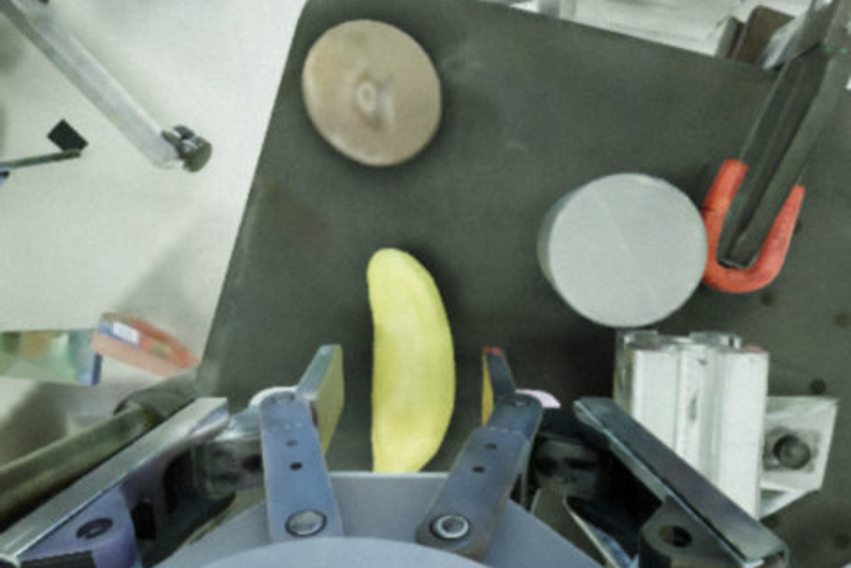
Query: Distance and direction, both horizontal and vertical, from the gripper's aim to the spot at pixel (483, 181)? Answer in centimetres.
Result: Relative to where the gripper currently aims, the spot at pixel (483, 181) lies 2.4 centimeters to the right and 5.5 centimeters up.
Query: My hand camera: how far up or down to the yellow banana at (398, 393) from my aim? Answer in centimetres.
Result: To line the gripper up with the yellow banana at (398, 393) in its own frame, it must move 1.3 centimeters down.
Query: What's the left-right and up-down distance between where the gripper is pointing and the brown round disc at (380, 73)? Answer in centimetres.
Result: Centering the claw on the brown round disc at (380, 73) means moving it 1.5 centimeters to the left and 9.4 centimeters up.
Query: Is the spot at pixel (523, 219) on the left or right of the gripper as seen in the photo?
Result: Aligning the TCP with the spot at pixel (523, 219) requires a shift to the right.
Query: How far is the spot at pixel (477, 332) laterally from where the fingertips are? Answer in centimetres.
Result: Measured left/right from the fingertips, the spot at pixel (477, 332) sits 2.2 centimeters to the right.
